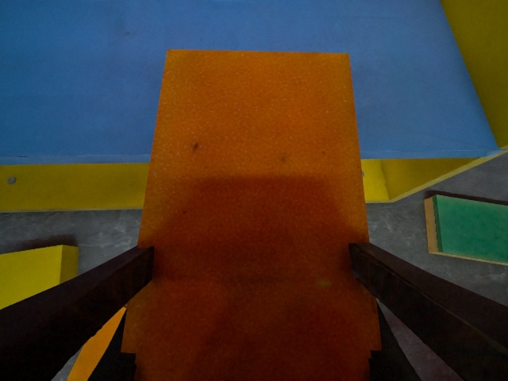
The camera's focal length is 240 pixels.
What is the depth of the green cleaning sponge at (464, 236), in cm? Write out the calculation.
Physical size: about 7.1 cm
Opposite edges: (461, 258), (471, 200)
Apparent size = sqrt((471 - 461)^2 + (258 - 200)^2) = 59 px
Distance from the camera = focal length * physical size / apparent size = 240 * 7.1 / 59 = 28.9 cm
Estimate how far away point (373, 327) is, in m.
0.063
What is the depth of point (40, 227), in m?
0.279
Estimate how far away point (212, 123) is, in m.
0.081
